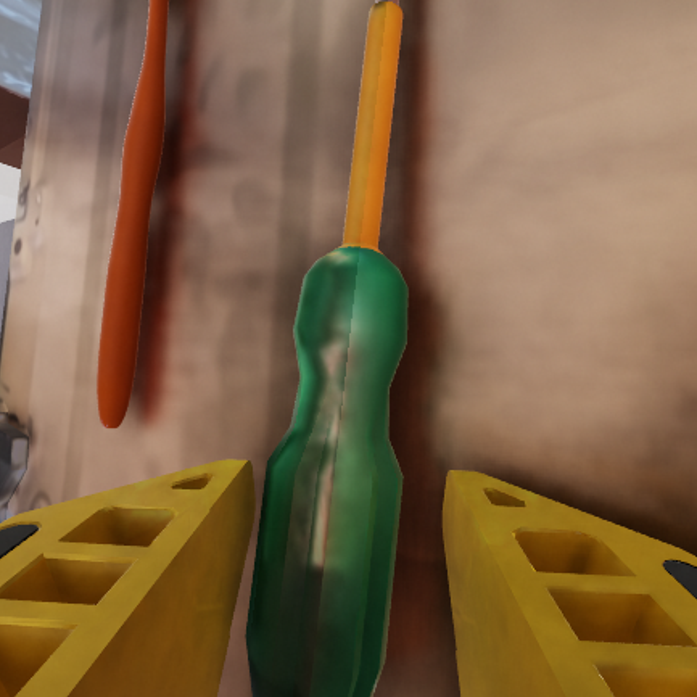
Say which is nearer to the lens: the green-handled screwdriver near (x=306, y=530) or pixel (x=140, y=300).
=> Pretty sure it's the green-handled screwdriver near (x=306, y=530).
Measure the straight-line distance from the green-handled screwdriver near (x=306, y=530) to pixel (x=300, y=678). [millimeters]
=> roughly 23 mm
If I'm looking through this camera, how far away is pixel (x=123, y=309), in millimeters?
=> Close to 153 mm.
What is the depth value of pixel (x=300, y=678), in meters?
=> Roughly 0.083 m.
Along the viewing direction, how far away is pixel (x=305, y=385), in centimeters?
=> Roughly 9.4 cm.
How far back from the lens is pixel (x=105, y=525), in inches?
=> Maybe 2.8 in.
